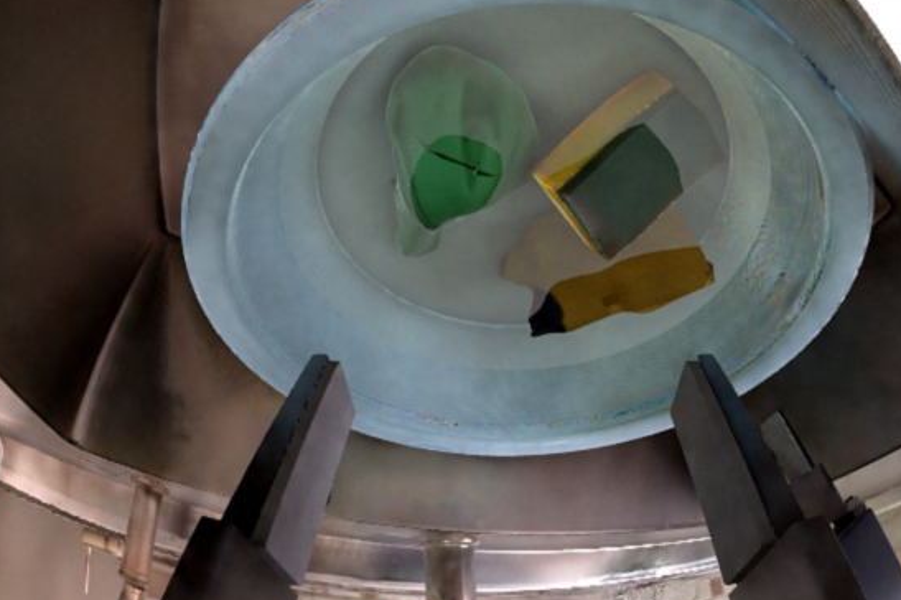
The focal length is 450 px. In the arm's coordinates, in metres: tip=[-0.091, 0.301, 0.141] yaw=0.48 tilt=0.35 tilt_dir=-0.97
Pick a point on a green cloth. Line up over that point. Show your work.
Green cloth: at (460, 167)
Spot straight below the gripper: (498, 99)
Offset right in the image ≈ -0.019 m
Offset up in the image ≈ -0.034 m
Image right, in the arm's axes = (cos(yaw), sin(yaw)) = (cos(0.48), sin(0.48)) = (0.887, 0.462)
Image up, in the arm's axes = (-sin(yaw), cos(yaw)) = (-0.462, 0.887)
Move = offset right * image right + offset up * image up = -0.019 * (0.887, 0.462) + (-0.034) * (-0.462, 0.887) = (-0.001, -0.039) m
New position = tip + move = (-0.091, 0.301) + (-0.001, -0.039) = (-0.092, 0.262) m
Length of the move = sqrt((-0.001)^2 + (-0.039)^2) = 0.039 m
Lined up before the move (within 0.02 m)? 0.039 >= 0.02, so no
